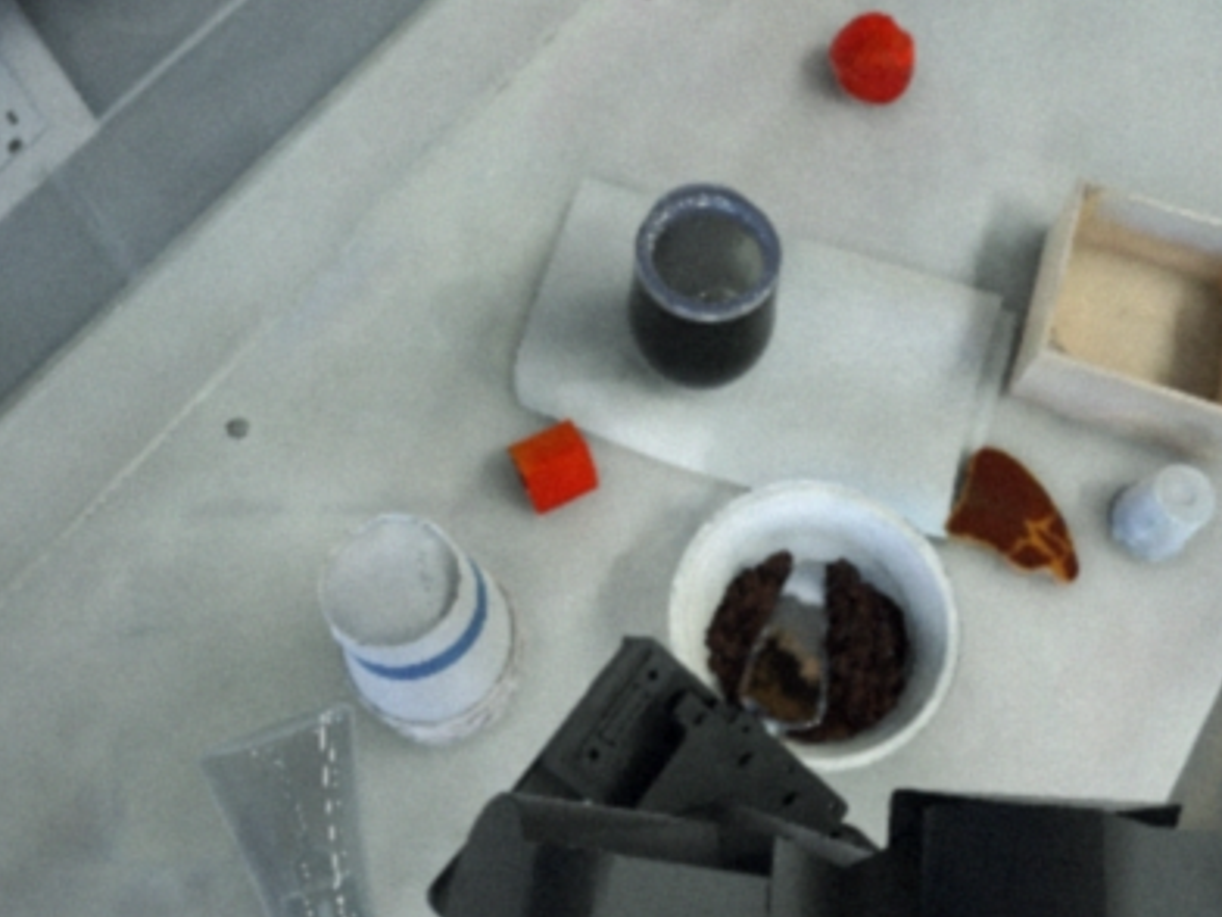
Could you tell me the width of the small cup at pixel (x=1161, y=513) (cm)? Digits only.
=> 6.4
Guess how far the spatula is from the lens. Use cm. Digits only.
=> 63.6
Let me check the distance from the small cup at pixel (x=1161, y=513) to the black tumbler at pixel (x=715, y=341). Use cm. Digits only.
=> 27.3
